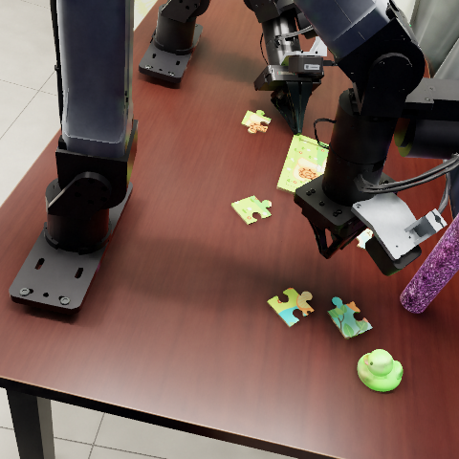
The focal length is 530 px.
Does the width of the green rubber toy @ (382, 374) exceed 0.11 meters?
no

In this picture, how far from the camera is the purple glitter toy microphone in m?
It's about 0.602 meters away.

